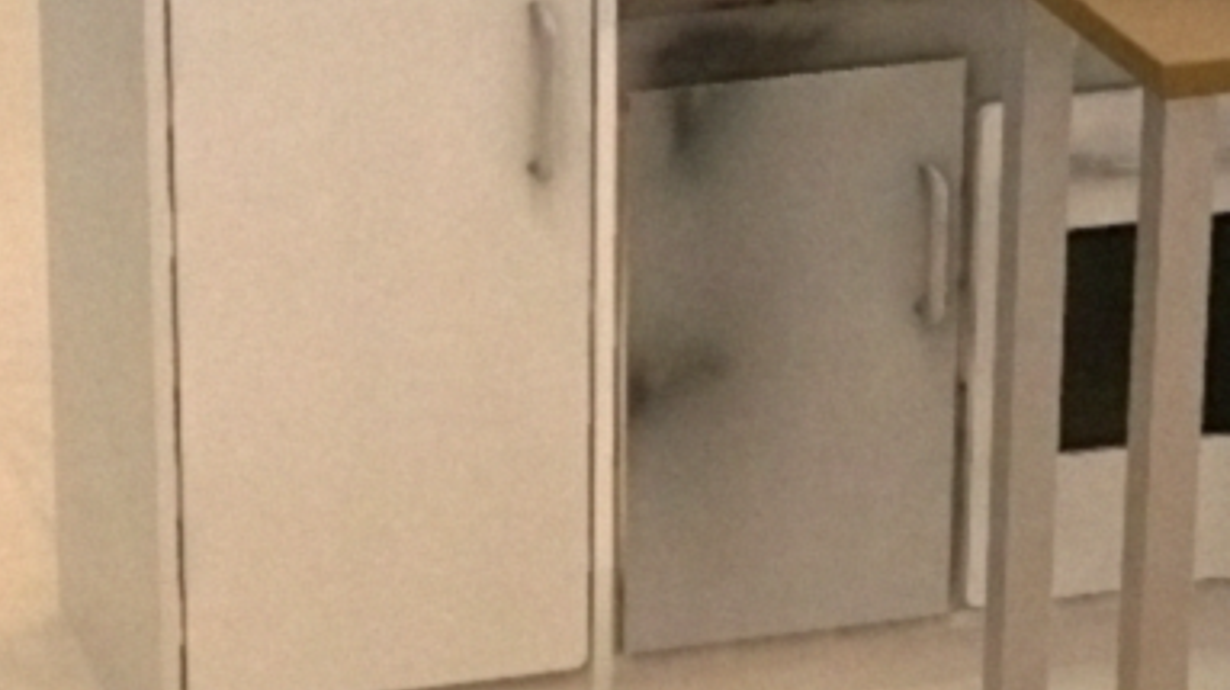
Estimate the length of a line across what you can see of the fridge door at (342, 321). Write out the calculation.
Actual span ≈ 26.2 cm
Edges: (173, 326), (590, 316)
Apparent span = sqrt((590 - 173)^2 + (326 - 316)^2) = 417 px
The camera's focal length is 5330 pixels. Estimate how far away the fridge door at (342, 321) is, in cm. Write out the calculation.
Distance = focal length * actual span / apparent span = 5330 * 26.2 / 417 = 334.9 cm
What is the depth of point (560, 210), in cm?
322.5
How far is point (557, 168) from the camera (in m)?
3.21
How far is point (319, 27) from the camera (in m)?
3.15
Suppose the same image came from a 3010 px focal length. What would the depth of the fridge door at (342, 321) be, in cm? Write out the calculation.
Distance = focal length * actual span / apparent span = 3010 * 26.2 / 417 = 189.1 cm
